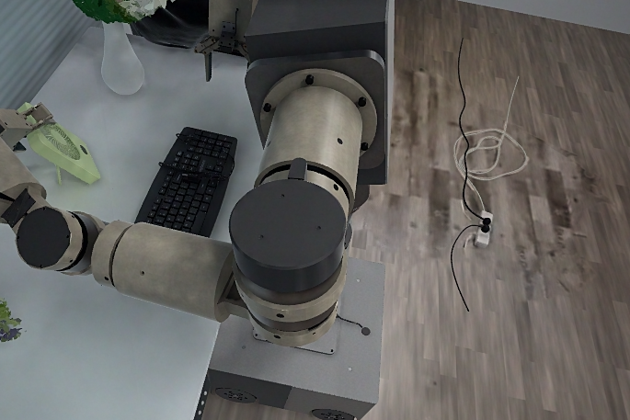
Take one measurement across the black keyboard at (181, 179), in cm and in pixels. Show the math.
True size ≈ 15.9 cm
Edges: (158, 171), (225, 194)
Size in the image = √((225 - 158)² + (194 - 171)²) = 71 px
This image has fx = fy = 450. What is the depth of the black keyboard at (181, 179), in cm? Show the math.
Distance = focal length × true size / size in the image = 450 × 15.9 / 71 = 100.8 cm
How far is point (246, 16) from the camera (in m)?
0.842
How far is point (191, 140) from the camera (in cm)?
107.1
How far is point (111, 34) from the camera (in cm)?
104.7
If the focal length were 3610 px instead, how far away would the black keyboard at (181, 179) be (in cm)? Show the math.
Distance = focal length × true size / size in the image = 3610 × 15.9 / 71 = 808.4 cm
